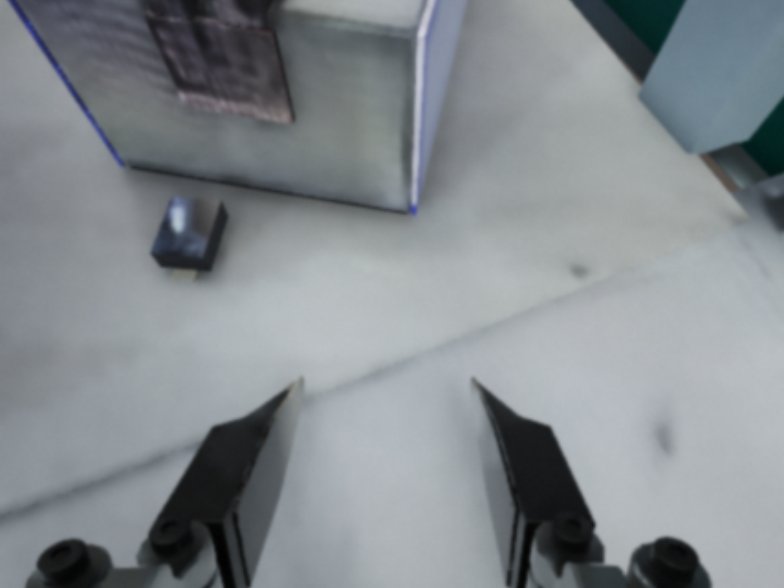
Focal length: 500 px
[INFO] the small electronic component located at (195, 239) or the surface at (632, 85) nearest fingertips: The small electronic component located at (195, 239)
[INFO] the surface at (482, 348) distance from lens: 18 cm
[INFO] the surface at (162, 48) depth along approach from the jaw tips: 5 cm
[INFO] sideways alignment to the surface at (162, 48): Left 7 cm
[INFO] Vertical direction from the gripper's centerline to the surface at (162, 48) in wrist view: Up
[INFO] the surface at (482, 348) left or right of hand: Right
